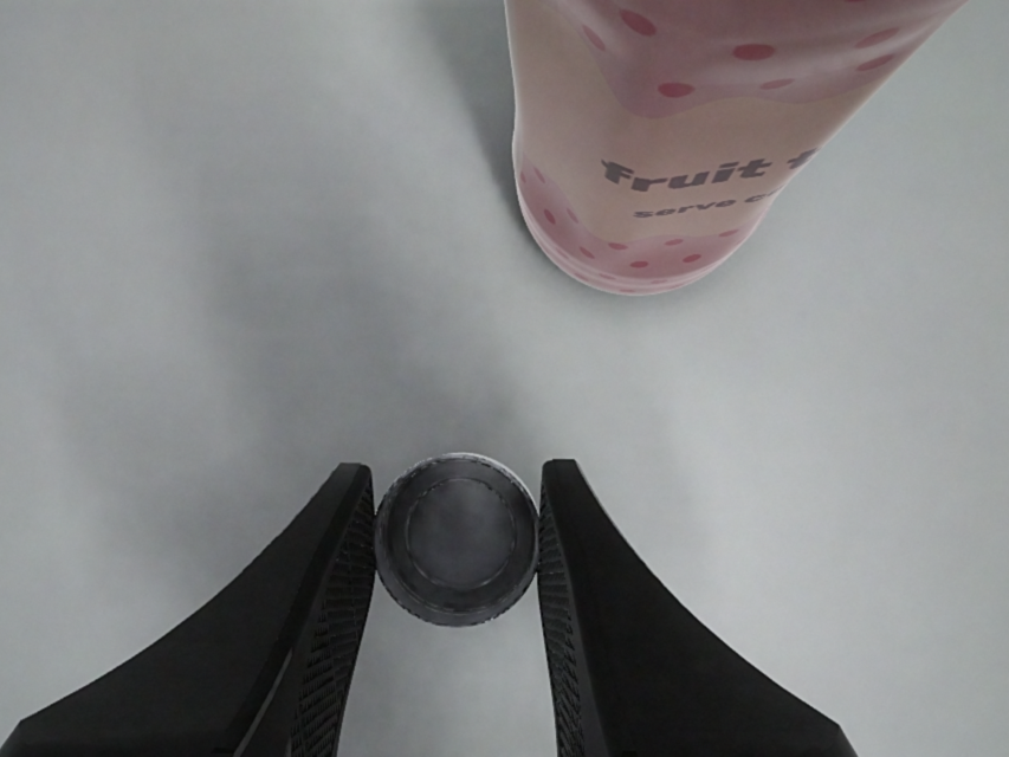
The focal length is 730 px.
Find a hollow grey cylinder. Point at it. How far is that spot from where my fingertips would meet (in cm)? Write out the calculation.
Where the fingertips would meet: at (457, 502), depth ~ 13.2 cm
Hollow grey cylinder: at (425, 528), depth ~ 14.0 cm
Ahead = object depth - fingertip depth = 14.0 - 13.2 = 0.8 cm
Right of the fingertips ~ -0.7 cm
Down from the fingertips ~ 0.6 cm
Total distance = sqrt(ahead**2 + right**2 + down**2) = sqrt(0.8**2 + (-0.7)**2 + 0.6**2) = 1.2 cm
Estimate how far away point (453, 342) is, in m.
0.211
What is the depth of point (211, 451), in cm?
21.3
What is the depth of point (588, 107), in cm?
10.6
